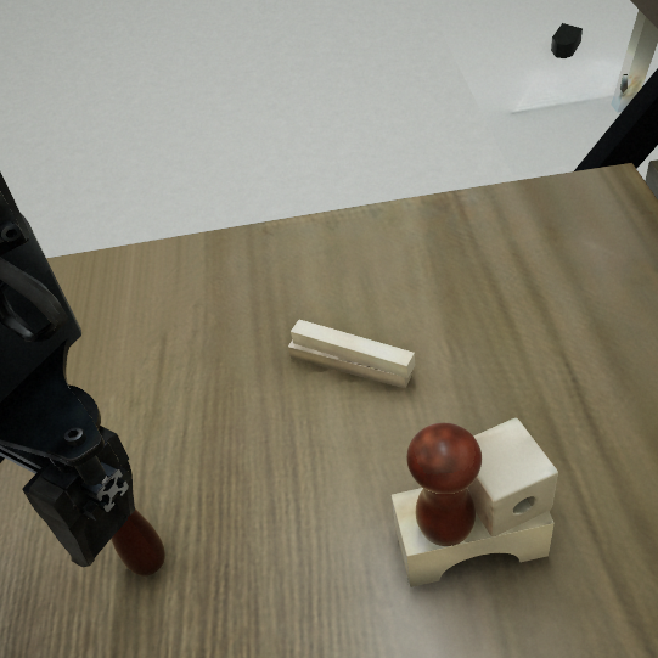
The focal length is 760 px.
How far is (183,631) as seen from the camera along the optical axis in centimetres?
32.8

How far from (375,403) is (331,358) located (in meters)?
0.035

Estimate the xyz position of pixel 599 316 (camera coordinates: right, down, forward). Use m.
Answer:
(0.151, -0.007, 0.420)

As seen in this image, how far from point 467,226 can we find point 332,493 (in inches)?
8.20

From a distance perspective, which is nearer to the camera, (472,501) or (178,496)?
(472,501)

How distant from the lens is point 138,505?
1.230 ft

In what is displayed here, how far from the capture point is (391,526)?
1.147 ft

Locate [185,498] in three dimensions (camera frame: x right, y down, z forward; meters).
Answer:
(-0.070, 0.083, 0.374)

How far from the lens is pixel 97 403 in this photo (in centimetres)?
42.4

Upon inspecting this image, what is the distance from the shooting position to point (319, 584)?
0.335 metres

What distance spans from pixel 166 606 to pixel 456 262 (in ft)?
0.842

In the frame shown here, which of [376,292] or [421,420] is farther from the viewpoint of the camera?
[376,292]

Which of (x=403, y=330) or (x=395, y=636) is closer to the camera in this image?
(x=395, y=636)

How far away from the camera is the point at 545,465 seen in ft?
0.964

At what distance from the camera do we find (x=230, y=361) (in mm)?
432

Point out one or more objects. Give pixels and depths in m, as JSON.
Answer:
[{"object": "light wooden stick", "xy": [299, 354], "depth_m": 0.421}, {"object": "dark red wooden pin", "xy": [449, 454], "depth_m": 0.269}, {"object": "light wooden block", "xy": [529, 535], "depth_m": 0.313}]

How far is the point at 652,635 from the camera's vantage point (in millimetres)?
302

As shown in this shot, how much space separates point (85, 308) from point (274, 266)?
121mm
